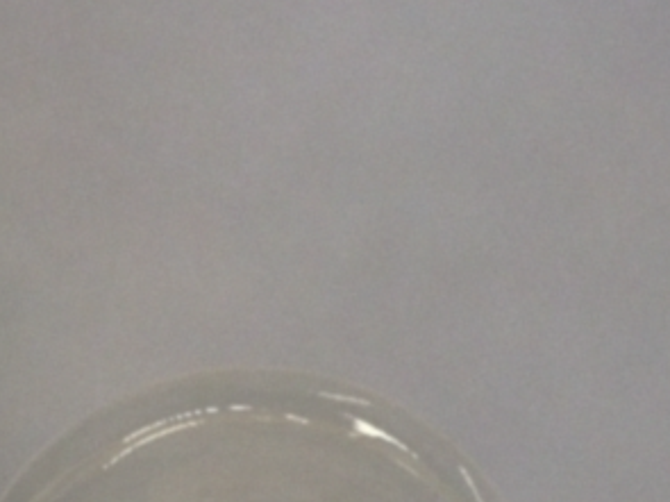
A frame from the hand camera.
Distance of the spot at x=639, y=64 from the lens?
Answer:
12.0 inches
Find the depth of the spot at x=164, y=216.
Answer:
15.0 inches
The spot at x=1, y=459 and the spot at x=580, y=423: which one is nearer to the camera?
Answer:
the spot at x=580, y=423
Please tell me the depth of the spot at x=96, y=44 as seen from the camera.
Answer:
14.4 inches
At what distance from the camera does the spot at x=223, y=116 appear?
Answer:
14.1 inches
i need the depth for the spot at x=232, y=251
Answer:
14.8 inches
